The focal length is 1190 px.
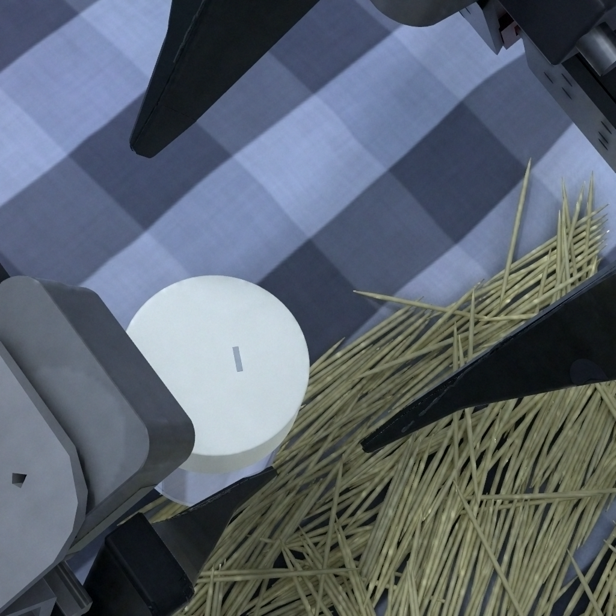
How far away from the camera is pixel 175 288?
0.32m

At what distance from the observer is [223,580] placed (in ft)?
1.31

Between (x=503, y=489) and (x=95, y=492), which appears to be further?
(x=503, y=489)

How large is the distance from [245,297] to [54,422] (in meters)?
0.13

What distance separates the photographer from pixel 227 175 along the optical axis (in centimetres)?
42.2

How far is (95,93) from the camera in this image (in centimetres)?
42.7

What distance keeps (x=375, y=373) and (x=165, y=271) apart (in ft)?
0.28

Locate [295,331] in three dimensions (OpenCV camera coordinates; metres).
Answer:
(-0.003, 0.006, 0.319)

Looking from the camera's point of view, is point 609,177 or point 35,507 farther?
point 609,177

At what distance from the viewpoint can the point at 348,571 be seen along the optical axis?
0.41m

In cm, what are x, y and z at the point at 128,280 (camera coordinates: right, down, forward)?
(-6.1, -1.0, 40.7)

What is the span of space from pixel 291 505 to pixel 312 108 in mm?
143

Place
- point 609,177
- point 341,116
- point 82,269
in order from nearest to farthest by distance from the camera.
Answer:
point 82,269, point 341,116, point 609,177

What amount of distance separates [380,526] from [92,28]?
0.679ft

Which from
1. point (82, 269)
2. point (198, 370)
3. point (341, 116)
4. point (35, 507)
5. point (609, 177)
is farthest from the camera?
point (609, 177)

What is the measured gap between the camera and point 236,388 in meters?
0.31

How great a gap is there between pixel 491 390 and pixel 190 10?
10.0 cm

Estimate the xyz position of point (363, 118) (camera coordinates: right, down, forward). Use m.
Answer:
(0.020, -0.069, 0.435)

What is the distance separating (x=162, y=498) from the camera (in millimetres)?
408

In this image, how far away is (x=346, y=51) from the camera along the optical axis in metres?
0.44

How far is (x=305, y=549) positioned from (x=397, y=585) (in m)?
0.03

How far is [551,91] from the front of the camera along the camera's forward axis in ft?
0.72

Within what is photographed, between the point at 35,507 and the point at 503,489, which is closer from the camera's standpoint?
the point at 35,507
